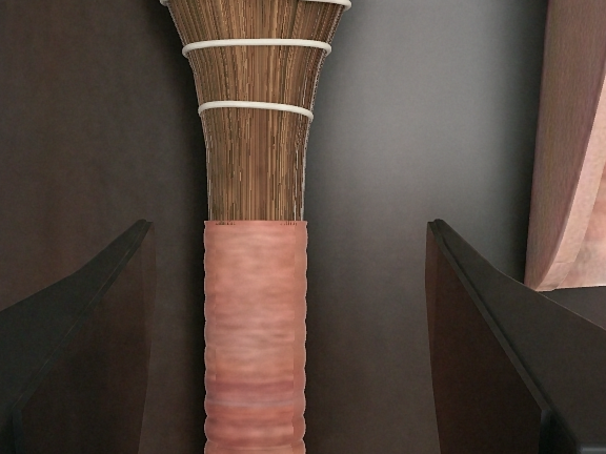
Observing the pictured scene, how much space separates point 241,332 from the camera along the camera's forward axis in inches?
9.68

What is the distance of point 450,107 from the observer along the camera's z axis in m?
0.276

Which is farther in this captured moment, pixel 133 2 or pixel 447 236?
pixel 133 2

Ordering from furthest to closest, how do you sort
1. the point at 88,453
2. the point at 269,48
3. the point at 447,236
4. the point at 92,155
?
1. the point at 92,155
2. the point at 269,48
3. the point at 447,236
4. the point at 88,453

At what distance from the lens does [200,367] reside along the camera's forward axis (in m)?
0.271

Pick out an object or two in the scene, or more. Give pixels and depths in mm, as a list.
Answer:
- broom (264,197): 247 mm

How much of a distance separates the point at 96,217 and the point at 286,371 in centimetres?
6.9

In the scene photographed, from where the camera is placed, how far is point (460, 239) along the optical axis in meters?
0.154

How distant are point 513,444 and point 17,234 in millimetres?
188

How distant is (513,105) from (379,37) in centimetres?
4.3

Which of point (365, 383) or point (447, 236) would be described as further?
point (365, 383)

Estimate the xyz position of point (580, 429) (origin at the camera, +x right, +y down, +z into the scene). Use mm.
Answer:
(27, 20, 95)

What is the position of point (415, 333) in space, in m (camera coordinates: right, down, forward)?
(0.032, 0.030, 0.276)

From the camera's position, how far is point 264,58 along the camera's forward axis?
24.7cm

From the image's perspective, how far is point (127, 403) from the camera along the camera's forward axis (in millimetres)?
146

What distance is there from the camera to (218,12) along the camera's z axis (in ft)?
0.811

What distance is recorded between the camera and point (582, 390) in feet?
0.339
